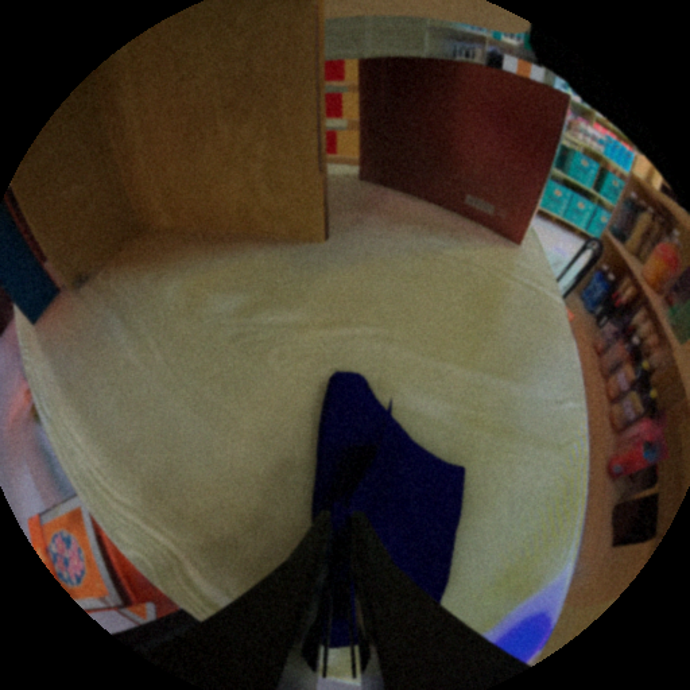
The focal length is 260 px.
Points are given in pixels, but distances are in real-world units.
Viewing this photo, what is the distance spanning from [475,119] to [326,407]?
379 mm

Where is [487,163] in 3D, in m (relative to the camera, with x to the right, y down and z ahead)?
(0.193, -0.246, 0.249)

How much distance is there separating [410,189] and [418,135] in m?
0.098

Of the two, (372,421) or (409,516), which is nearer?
(409,516)

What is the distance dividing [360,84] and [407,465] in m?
0.496

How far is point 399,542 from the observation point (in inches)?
4.06

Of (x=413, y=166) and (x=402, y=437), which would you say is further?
(x=413, y=166)

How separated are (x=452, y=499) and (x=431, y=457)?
0.092ft

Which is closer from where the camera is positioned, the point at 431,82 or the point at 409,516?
the point at 409,516

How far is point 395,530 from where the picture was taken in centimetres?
10.7

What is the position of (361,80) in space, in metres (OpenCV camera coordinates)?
(0.026, -0.415, 0.247)

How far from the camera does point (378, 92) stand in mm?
253

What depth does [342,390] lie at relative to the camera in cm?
16.0

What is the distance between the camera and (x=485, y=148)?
0.234 m

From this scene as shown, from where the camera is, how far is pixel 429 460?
0.132 meters

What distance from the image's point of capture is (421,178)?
33.6 centimetres

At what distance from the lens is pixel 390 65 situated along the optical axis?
204mm
